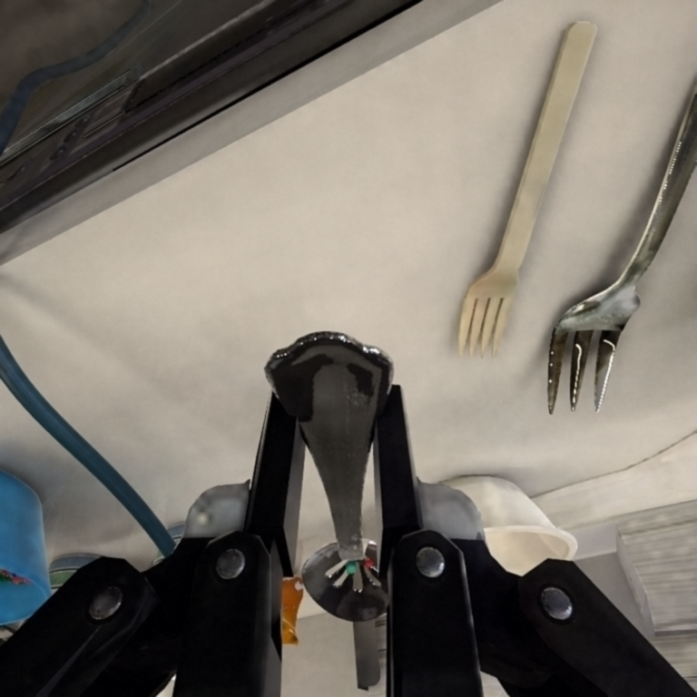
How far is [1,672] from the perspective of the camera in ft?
0.21

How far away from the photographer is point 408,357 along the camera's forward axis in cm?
26.4

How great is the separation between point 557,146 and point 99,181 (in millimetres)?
200

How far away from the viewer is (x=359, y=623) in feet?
1.50

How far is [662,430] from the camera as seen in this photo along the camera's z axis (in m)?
0.35

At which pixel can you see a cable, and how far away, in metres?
(162, 542), 0.246 metres

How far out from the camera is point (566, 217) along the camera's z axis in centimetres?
20.4

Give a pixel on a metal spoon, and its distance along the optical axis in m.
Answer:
(337, 413), 0.101 m

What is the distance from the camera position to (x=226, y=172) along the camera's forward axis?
17.9 cm

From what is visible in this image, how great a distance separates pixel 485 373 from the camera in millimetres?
280

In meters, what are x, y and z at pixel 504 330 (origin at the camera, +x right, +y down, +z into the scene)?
(0.085, -0.010, 0.254)

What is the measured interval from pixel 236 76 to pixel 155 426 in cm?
20.5

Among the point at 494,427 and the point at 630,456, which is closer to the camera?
the point at 494,427

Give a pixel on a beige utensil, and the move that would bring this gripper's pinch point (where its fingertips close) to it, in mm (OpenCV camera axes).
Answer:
(573, 58), offset (77, -111, 38)

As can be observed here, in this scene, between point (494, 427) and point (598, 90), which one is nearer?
point (598, 90)

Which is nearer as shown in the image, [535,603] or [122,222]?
[535,603]

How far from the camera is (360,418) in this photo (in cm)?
10.4

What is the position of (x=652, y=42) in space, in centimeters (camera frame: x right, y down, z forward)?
(10.2, -10.3, 15.7)

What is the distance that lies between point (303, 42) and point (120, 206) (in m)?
0.10

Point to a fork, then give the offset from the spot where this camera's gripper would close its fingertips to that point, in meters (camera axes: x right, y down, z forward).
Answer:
(613,309), offset (0.141, -0.035, 0.125)

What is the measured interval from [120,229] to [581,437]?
12.92 inches
